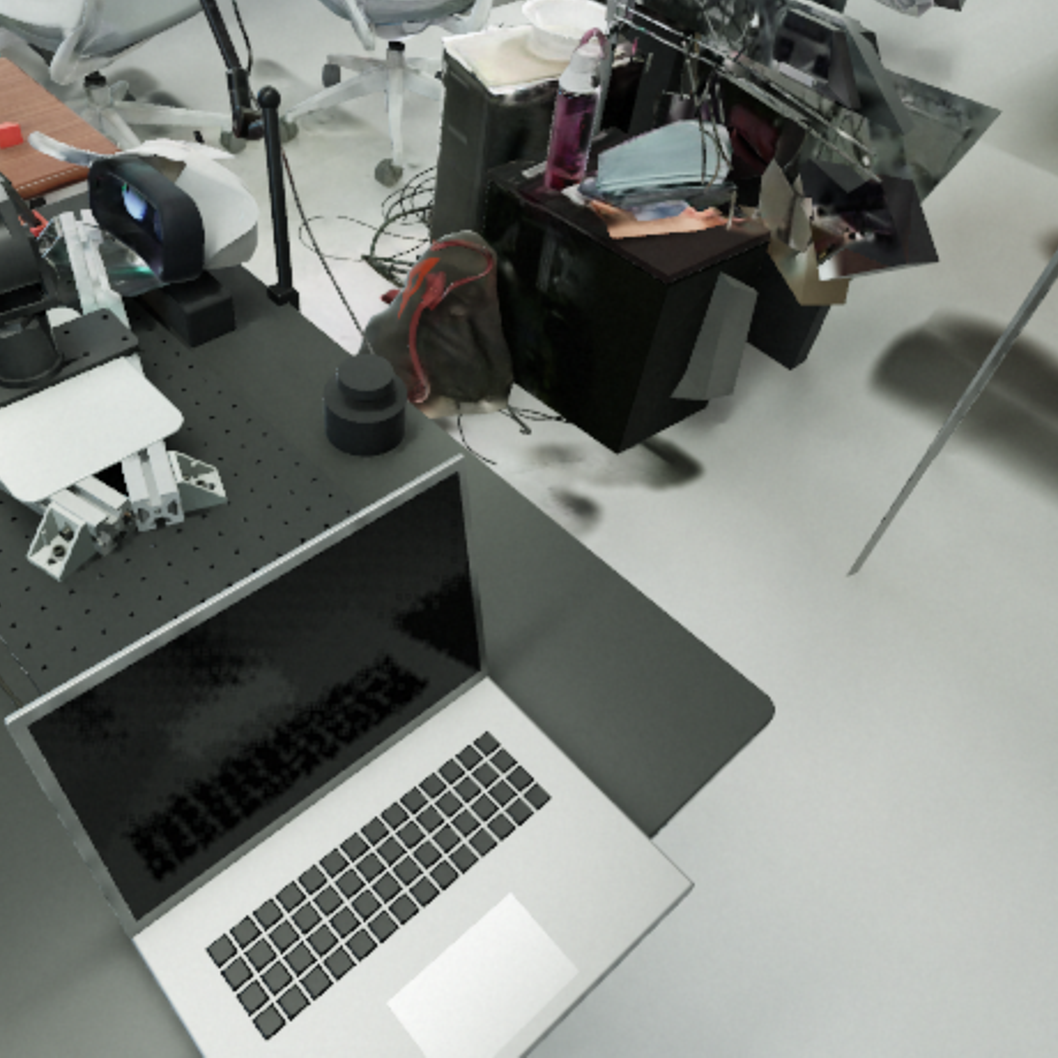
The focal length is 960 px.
Does the black stepped cylinder at (350, 417) surpass 5.5 centimetres in width? Return a boolean.
true

Give the depth of the black stepped cylinder at (350, 417) relative to the camera.
about 88.1 centimetres

